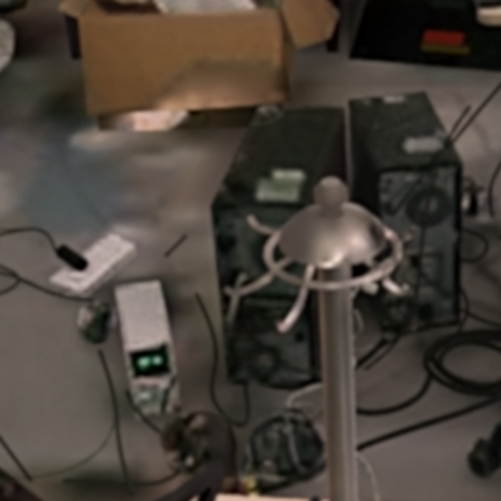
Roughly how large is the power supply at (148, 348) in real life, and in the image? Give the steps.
Physical size ≈ 24.5 cm
Edge pixels: (137, 283), (160, 416)
Size in pixels = sqrt((160 - 137)^2 + (416 - 283)^2) = 135 px
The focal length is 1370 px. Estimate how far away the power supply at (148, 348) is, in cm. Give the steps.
Depth = focal length * physical size / size in pixels = 1370 * 24.5 / 135 = 248.6 cm
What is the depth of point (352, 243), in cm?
73.3
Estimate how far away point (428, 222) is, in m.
2.37
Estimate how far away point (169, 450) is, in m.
2.20
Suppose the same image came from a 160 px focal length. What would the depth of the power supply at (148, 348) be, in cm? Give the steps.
Depth = focal length * physical size / size in pixels = 160 * 24.5 / 135 = 29.0 cm
